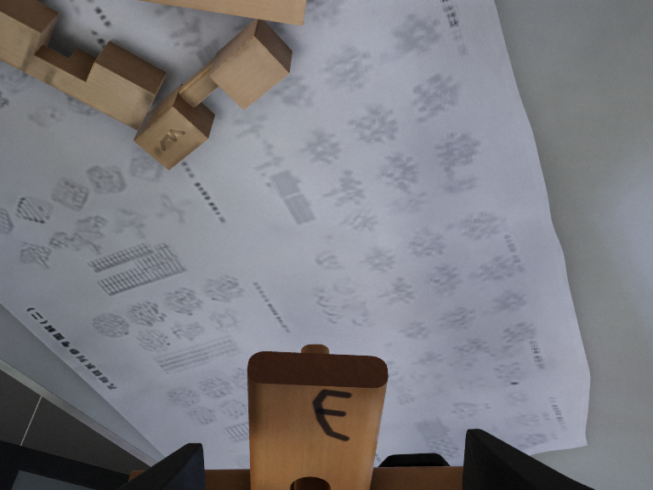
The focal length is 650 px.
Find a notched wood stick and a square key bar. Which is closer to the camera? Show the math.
Notched wood stick: at (286, 441), depth ≈ 13.6 cm
Square key bar: at (261, 55), depth ≈ 24.0 cm
Compare the depths: 13.6 < 24.0
Answer: notched wood stick
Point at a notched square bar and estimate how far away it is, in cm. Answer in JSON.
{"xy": [114, 70], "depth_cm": 24.6}
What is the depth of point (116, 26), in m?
0.255
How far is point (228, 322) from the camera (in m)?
0.366
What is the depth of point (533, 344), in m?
0.373
